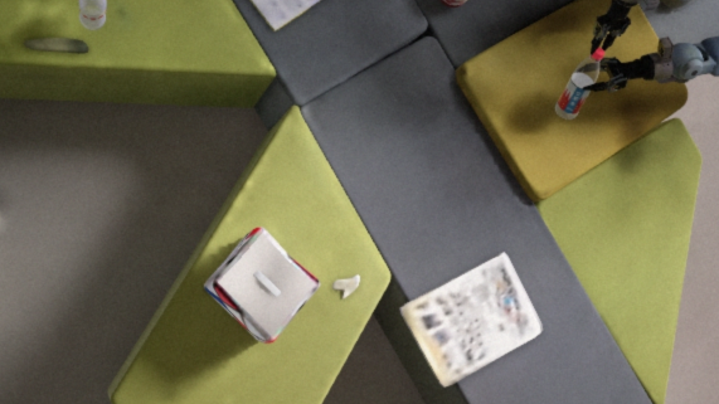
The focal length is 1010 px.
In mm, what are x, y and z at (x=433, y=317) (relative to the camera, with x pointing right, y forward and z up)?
(200, 2722, -311)

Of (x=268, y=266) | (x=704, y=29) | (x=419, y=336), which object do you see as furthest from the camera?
(x=704, y=29)

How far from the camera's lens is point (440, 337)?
272.0 cm

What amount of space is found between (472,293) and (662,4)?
3.872 feet

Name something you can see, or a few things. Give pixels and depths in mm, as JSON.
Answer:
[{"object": "white illustrated book", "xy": [496, 298], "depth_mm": 2776}, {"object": "clear water bottle", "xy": [588, 67], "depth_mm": 2667}, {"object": "white patterned bag", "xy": [263, 305], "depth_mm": 2408}]

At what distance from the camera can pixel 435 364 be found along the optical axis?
2707 millimetres

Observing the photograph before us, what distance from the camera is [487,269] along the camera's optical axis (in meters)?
2.778

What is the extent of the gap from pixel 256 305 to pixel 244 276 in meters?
0.074

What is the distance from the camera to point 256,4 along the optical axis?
270.3 cm

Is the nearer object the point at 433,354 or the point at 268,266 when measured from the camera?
the point at 268,266

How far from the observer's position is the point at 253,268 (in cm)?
241.2

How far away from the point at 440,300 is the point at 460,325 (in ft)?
0.290

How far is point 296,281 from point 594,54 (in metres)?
0.980

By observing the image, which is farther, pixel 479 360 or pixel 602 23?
pixel 479 360

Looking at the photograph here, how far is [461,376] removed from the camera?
107.20 inches

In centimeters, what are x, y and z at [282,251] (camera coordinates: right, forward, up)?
(-18.5, 244.0, -11.8)

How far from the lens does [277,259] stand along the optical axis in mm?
2431

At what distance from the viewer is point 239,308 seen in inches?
94.34
